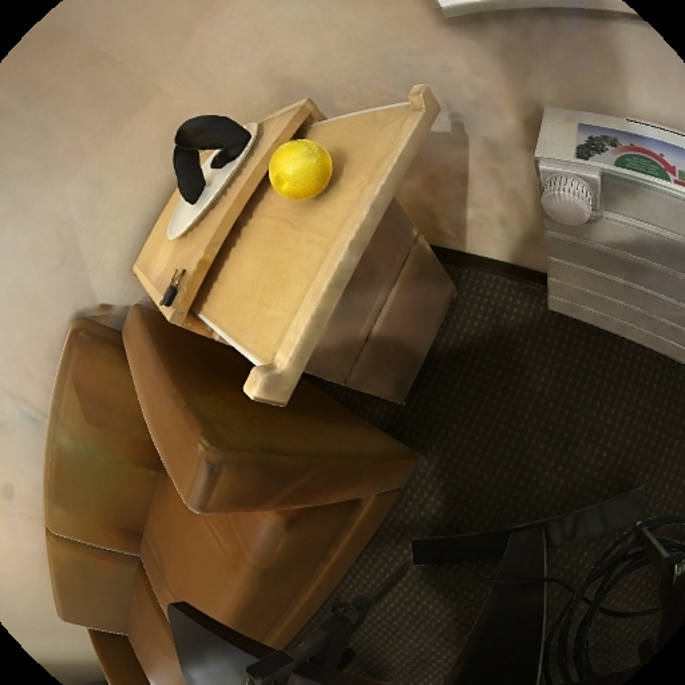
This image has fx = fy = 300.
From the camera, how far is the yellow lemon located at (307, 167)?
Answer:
0.261 meters
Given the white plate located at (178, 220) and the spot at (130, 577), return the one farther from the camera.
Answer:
the spot at (130, 577)
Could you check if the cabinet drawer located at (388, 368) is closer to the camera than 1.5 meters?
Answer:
yes
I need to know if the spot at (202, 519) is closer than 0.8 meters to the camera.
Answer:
yes
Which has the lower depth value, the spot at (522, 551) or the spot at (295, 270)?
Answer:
the spot at (295, 270)
